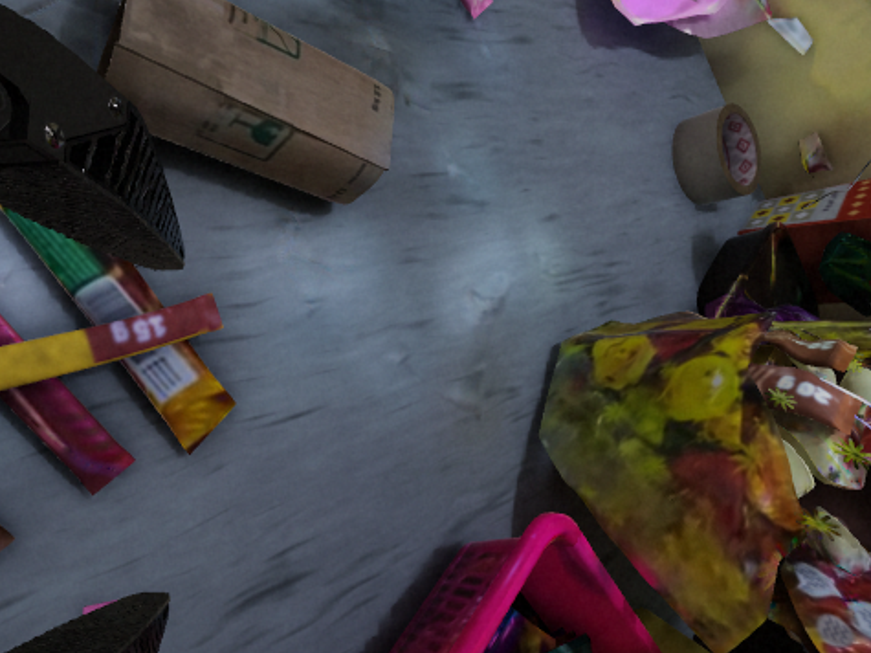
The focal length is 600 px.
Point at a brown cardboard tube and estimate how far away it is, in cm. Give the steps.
Pixel: (308, 99)
Endpoints: (112, 26), (384, 170)
Apparent span = sqrt((384 - 112)^2 + (170 - 26)^2) = 308 px
Physical span ≈ 15.4 cm
Distance = focal length * physical span / apparent span = 600 * 15.4 / 308 = 30.0 cm
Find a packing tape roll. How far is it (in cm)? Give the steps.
Pixel: (727, 132)
Endpoints: (702, 113), (731, 199)
Apparent span = sqrt((731 - 702)^2 + (199 - 113)^2) = 91 px
Physical span ≈ 9.0 cm
Distance = focal length * physical span / apparent span = 600 * 9.0 / 91 = 59.3 cm
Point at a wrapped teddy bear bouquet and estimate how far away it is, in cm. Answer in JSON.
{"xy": [677, 455], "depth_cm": 36.8}
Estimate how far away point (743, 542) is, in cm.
33.5
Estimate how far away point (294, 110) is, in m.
0.30
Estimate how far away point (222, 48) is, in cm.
28.0
